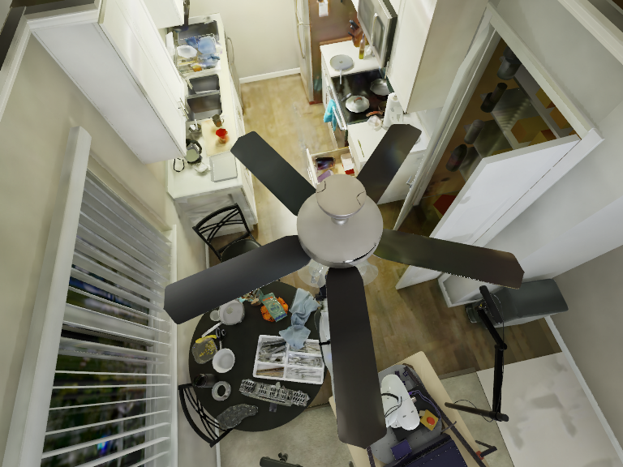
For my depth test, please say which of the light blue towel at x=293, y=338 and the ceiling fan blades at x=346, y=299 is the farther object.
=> light blue towel
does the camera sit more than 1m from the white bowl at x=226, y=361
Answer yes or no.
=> yes
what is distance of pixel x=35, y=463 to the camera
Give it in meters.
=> 1.00
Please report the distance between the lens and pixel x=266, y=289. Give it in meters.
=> 2.50
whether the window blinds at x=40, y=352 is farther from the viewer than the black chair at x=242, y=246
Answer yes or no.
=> no
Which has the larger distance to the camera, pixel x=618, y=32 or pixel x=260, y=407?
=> pixel x=260, y=407
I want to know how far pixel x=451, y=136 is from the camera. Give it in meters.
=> 2.65
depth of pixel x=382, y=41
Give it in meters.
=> 2.40
